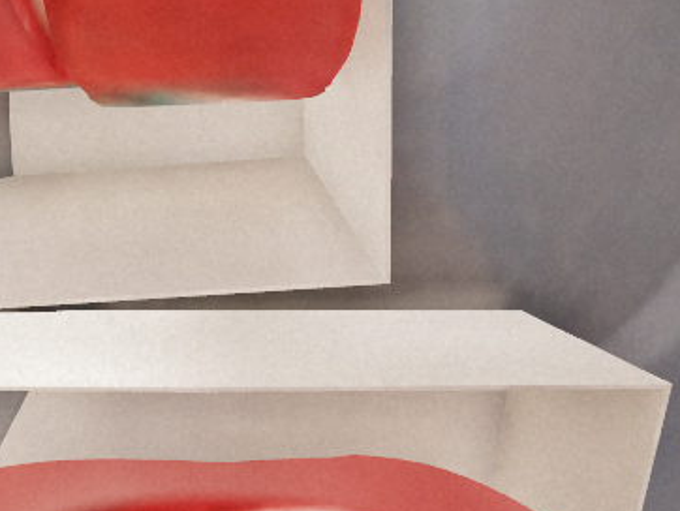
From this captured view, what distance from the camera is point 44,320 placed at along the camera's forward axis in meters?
0.142

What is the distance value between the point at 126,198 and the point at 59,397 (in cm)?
5.1

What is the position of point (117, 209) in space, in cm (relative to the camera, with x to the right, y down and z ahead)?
(-3.8, -0.8, 12.7)

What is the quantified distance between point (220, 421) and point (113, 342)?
1.53 inches

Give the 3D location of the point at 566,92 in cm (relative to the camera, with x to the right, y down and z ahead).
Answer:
(4.1, -3.0, 15.0)

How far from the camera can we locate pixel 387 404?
0.551 ft

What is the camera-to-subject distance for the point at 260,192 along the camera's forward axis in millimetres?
133

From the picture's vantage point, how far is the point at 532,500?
0.550 feet

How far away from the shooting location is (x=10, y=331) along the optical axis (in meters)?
0.135

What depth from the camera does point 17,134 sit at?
13.2 cm

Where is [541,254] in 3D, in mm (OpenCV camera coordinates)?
(39, -1, 165)

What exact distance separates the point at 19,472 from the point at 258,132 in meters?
0.069

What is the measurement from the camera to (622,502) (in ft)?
0.470

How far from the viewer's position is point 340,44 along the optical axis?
0.074 m

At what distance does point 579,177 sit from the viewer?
15.9 cm
